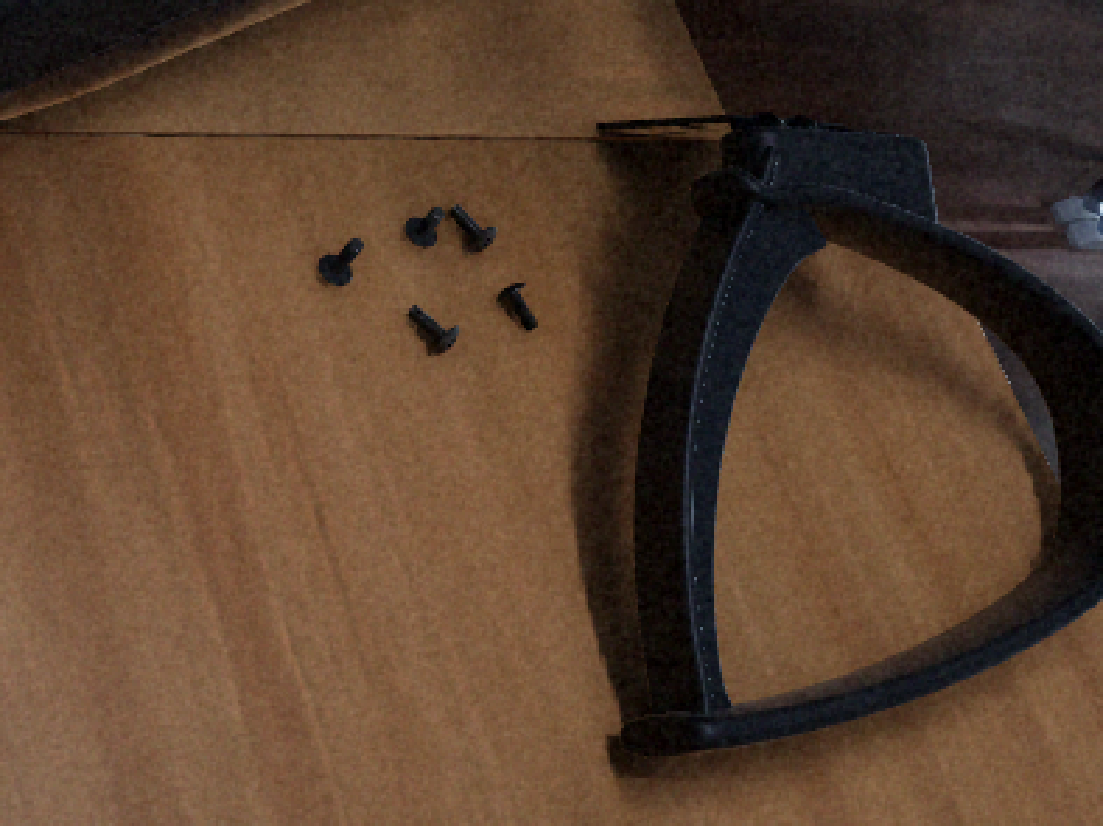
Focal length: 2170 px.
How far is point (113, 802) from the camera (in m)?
0.70
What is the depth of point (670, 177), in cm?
101.0
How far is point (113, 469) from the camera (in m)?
0.77
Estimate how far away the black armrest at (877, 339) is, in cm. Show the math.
Real size: about 24.4 cm
Edges: (869, 129), (893, 708)
Size in pixels = sqrt((893 - 869)^2 + (708 - 129)^2) = 579 px
Distance = focal length * real size / size in pixels = 2170 * 24.4 / 579 = 91.4 cm
